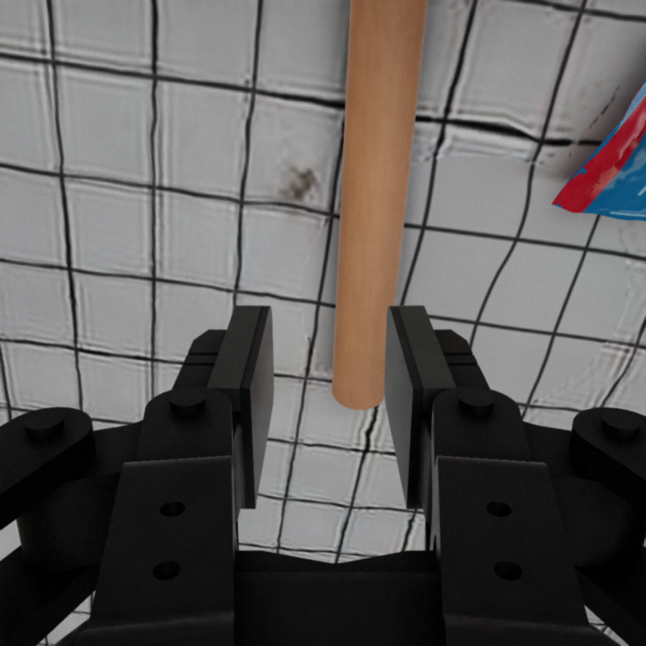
[INFO] closer to TCP (the spot at pixel (358, 358)/the wooden stick @ (374, 28)): wooden stick @ (374, 28)
[INFO] the spot at pixel (360, 74) horizontal side vs hand: right
[INFO] the spot at pixel (421, 49) distance from fingertips (centimeters): 15.9
[INFO] the spot at pixel (360, 74) forward separation from the fingertips along the approach axis (centimeters): 14.5
